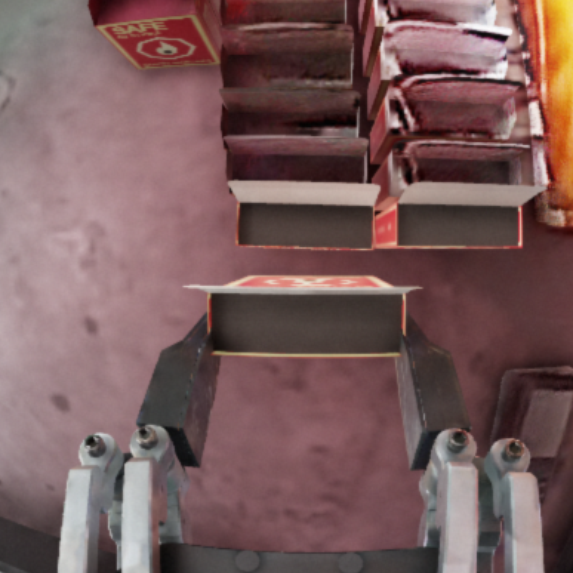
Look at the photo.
Which one is more distant from the lens: the spot at pixel (x=468, y=555) or the open red box at pixel (x=356, y=324)?
the open red box at pixel (x=356, y=324)
Ranking the spot at pixel (x=384, y=173) and the spot at pixel (x=453, y=145) by distance from the camera, which comes out farther?
the spot at pixel (x=384, y=173)
Estimate the camera's range to the spot at pixel (x=265, y=199). Give it in millimetres.
approx. 177 mm
depth from camera for the spot at pixel (x=569, y=385)
Give it in millimetres.
approx. 237 mm
how far is it the spot at pixel (x=265, y=199) to the open red box at pixel (x=356, y=324)
Give it in millimetres.
approx. 74 mm
Is the spot at pixel (x=277, y=234) in excess of 400 mm from the lens? True or false?
false
